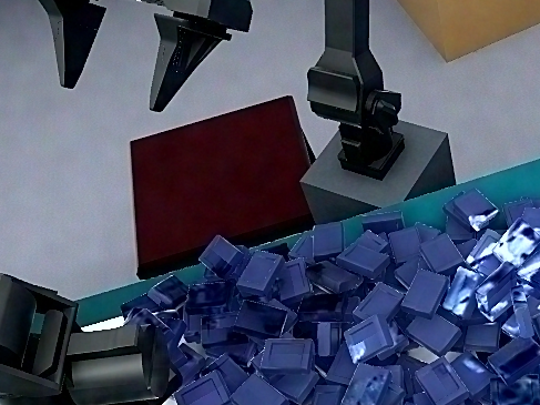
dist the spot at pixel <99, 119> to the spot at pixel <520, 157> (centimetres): 116
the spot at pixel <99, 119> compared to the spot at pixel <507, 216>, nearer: spot at pixel <507, 216>
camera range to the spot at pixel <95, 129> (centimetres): 247
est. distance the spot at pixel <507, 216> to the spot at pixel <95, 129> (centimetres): 170
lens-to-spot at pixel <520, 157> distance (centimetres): 201
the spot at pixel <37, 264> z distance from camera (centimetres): 220
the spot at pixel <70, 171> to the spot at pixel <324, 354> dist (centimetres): 163
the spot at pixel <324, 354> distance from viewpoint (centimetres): 87
